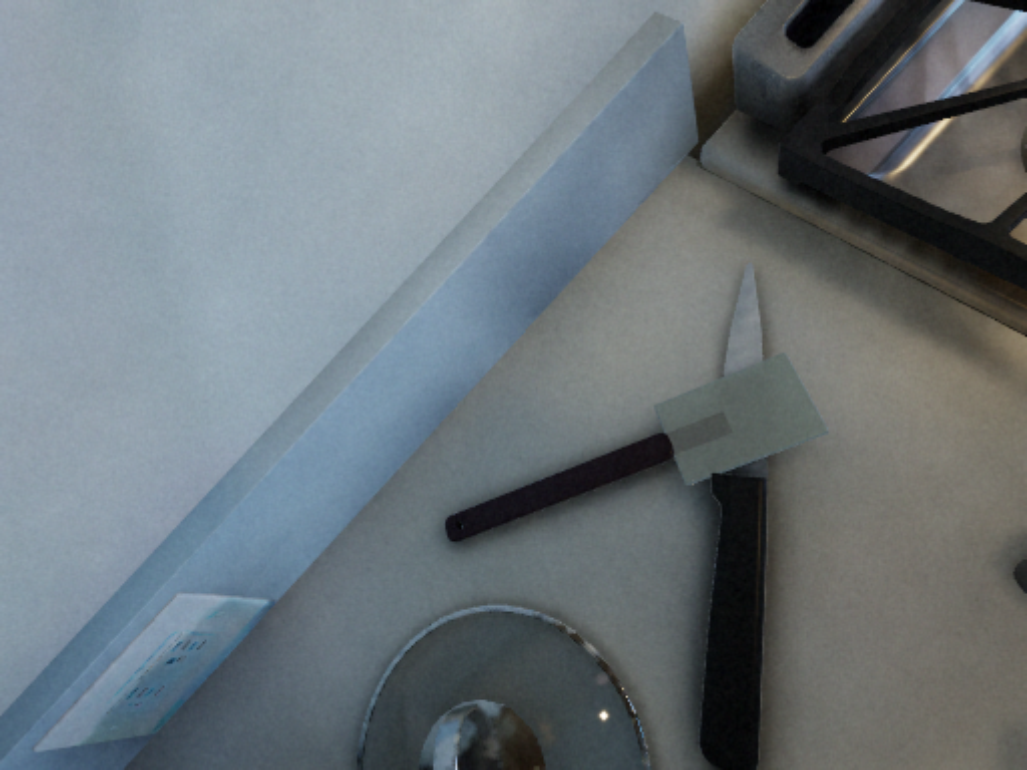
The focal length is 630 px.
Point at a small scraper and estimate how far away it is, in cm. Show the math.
Pixel: (701, 418)
Edge pixels: (447, 536), (808, 391)
Size in the image = sqrt((808 - 447)**2 + (536 - 391)**2) = 389 px
Physical size ~ 23.4 cm
Depth = focal length * physical size / size in the image = 630 * 23.4 / 389 = 37.9 cm
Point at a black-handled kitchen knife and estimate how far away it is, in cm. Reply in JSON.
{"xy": [725, 702], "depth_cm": 31.3}
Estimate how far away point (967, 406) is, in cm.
33.7
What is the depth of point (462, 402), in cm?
44.7
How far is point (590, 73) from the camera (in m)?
0.37
